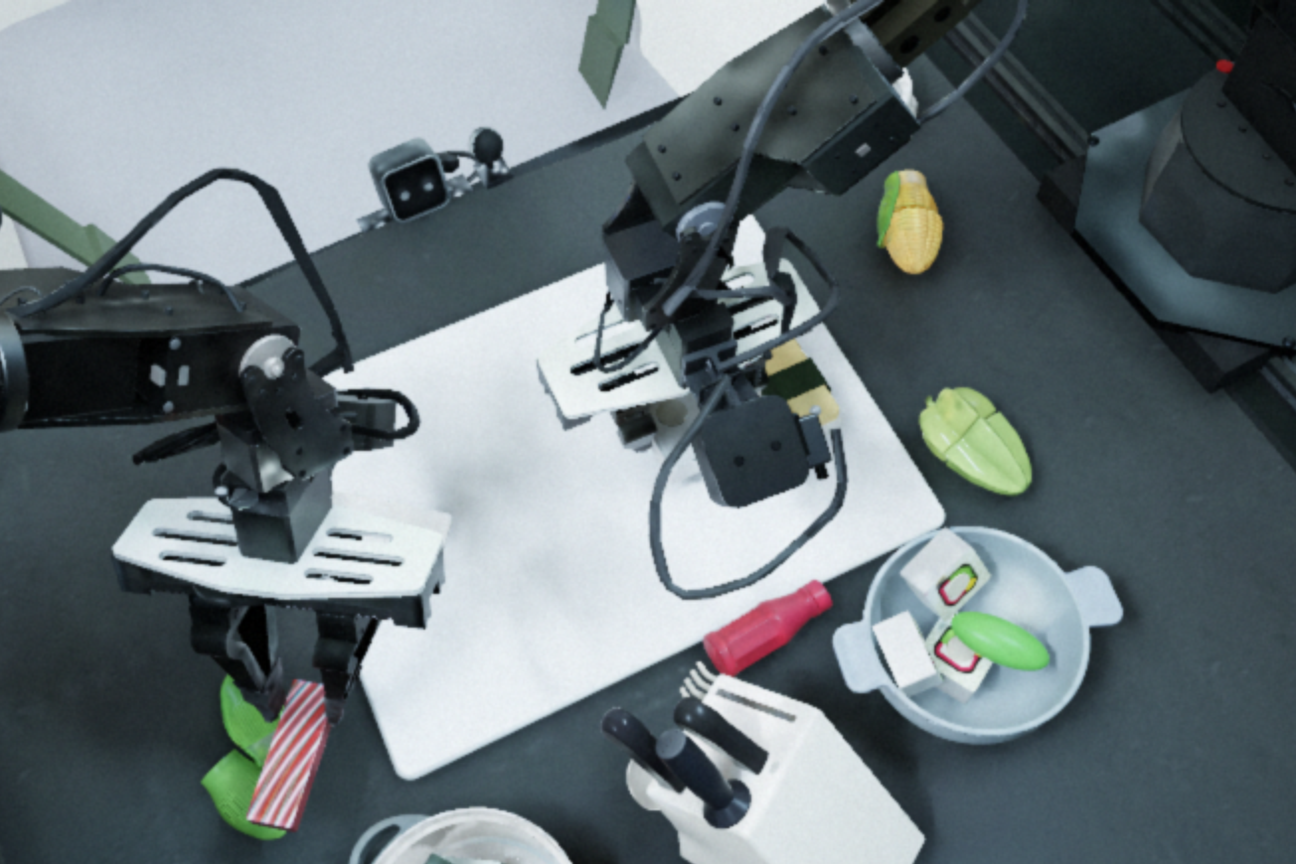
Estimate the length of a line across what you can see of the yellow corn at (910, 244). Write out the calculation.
True size ≈ 4.2 cm
Edge pixels: (902, 269), (923, 208)
Size in the image = √((923 - 902)² + (269 - 208)²) = 65 px
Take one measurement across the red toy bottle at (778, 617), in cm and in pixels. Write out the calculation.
True size ≈ 7.8 cm
Edge pixels: (712, 660), (824, 588)
Size in the image = √((824 - 712)² + (660 - 588)²) = 133 px
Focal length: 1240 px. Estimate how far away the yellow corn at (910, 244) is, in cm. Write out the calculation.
Distance = focal length · true size / size in the image = 1240 · 4.2 / 65 = 80.1 cm
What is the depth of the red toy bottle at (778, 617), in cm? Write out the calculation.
Distance = focal length · true size / size in the image = 1240 · 7.8 / 133 = 72.7 cm
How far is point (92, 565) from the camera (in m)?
0.77
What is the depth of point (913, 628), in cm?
66.6
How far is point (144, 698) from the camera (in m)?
0.73
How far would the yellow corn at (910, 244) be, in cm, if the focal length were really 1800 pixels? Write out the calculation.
Distance = focal length · true size / size in the image = 1800 · 4.2 / 65 = 116.3 cm
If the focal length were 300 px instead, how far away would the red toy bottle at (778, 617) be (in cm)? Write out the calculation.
Distance = focal length · true size / size in the image = 300 · 7.8 / 133 = 17.6 cm
